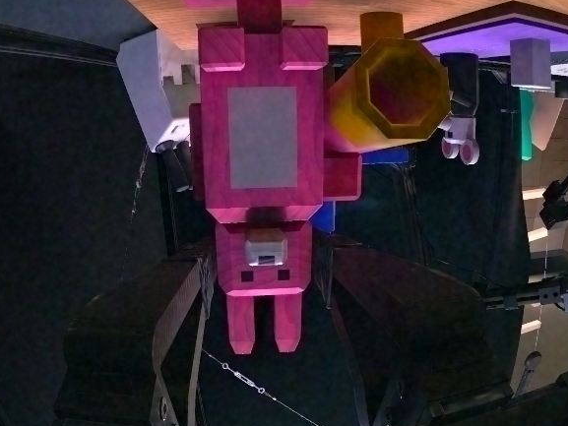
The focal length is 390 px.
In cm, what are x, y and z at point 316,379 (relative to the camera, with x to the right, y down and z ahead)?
(8.8, 43.1, 94.8)

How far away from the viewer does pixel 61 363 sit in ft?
1.180

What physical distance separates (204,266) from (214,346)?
2.802 feet

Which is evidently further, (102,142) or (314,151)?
(102,142)

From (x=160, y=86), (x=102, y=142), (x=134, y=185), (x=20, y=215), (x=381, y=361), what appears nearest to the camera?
(x=381, y=361)

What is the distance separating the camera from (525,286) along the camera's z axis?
1.713 feet

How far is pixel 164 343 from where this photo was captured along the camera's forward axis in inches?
3.00

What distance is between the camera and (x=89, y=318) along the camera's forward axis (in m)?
0.070

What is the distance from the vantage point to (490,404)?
0.062 meters

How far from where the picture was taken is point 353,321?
0.385 ft

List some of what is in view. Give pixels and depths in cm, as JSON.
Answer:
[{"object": "rabbit", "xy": [251, 109], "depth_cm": 11.0}]

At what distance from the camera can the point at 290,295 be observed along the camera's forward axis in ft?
0.469

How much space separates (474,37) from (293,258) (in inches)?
5.55

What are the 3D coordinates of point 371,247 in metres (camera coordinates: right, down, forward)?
(0.208, 0.082, 0.907)

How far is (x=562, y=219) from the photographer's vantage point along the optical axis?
77.6cm

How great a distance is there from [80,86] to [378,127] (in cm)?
46.1

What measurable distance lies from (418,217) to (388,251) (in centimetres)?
27.8
